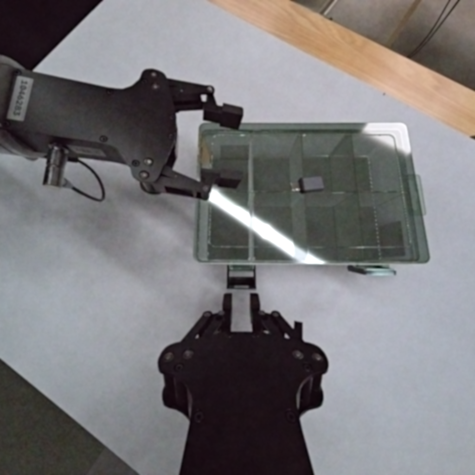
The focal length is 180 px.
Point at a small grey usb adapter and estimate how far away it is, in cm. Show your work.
Pixel: (303, 187)
Endpoints: (290, 187), (322, 183)
Apparent size = sqrt((322 - 290)^2 + (187 - 183)^2) = 32 px
True size: about 2.6 cm
Depth = focal length * true size / apparent size = 180 * 2.6 / 32 = 14.6 cm
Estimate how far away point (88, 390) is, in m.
0.18
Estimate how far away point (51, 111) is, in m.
0.12
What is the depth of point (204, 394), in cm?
7.9
